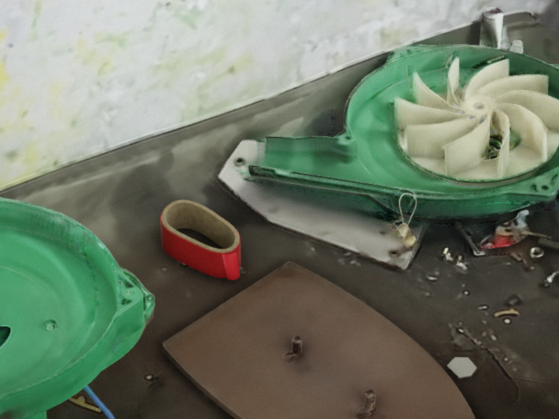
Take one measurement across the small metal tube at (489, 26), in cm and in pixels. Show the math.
Actual size ~ 1.7 cm
Opposite edges: (481, 26), (502, 28)
Size in pixels = sqrt((502 - 481)**2 + (28 - 26)**2) = 21 px
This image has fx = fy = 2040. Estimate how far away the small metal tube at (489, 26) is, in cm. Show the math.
Distance from the camera = focal length * actual size / size in pixels = 2040 * 1.7 / 21 = 165.1 cm
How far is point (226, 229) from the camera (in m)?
1.50
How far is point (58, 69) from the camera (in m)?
1.44
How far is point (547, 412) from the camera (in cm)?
138.9
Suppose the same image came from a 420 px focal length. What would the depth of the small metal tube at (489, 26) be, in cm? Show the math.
Distance from the camera = focal length * actual size / size in pixels = 420 * 1.7 / 21 = 34.0 cm
